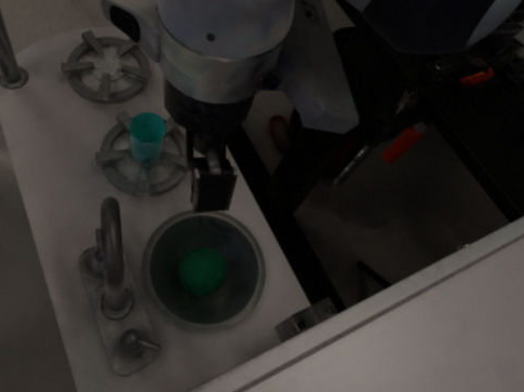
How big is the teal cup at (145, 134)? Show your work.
Real size ≈ 7.2 cm
Edges: (139, 161), (151, 113)
Apparent size = √((151 - 139)² + (161 - 113)²) = 49 px
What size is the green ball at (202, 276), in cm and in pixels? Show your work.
Real size ≈ 6.5 cm
Edges: (202, 247), (202, 296)
Apparent size = 296 - 247 = 49 px
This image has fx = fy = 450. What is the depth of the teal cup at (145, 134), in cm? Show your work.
Depth = focal length · real size / apparent size = 450 · 7.2 / 49 = 66.1 cm
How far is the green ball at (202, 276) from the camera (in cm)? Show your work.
Depth = focal length · real size / apparent size = 450 · 6.5 / 49 = 59.7 cm
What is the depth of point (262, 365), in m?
0.200
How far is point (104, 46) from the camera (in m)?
0.765
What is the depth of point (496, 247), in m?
0.249
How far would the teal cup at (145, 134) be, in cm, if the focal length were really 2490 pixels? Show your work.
Depth = focal length · real size / apparent size = 2490 · 7.2 / 49 = 365.9 cm
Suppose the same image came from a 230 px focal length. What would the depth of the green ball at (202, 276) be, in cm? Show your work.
Depth = focal length · real size / apparent size = 230 · 6.5 / 49 = 30.5 cm
